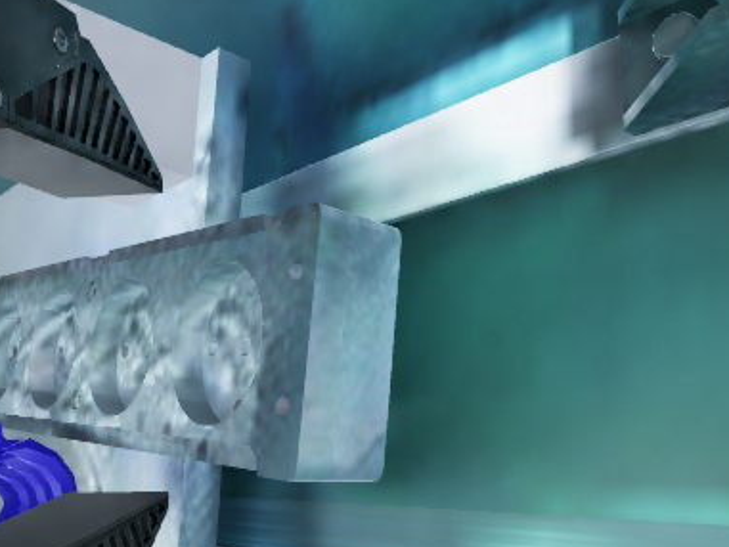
1. What's the z-distance of the surface at (222, 306) from the camera?
18.8 centimeters
2. What distance separates the grey metal block at (280, 312) from the camera?
15.6 centimeters
3. I'd like to know how much farther the surface at (190, 360) is than the surface at (274, 291) from where the camera is.
2.9 centimeters
4. Can you tell how far the surface at (31, 175) is from the camera?
17.7 centimeters
5. How long would a straight line from the grey metal block at (280, 312) to the surface at (203, 343) be?
4.3 centimeters
6. distance camera the surface at (335, 396)
15.1 centimeters
7. What's the camera depth reading for the surface at (203, 343)?
19.1 centimeters
8. Compute the depth of the surface at (199, 255) in camera coordinates.
18.4 centimeters
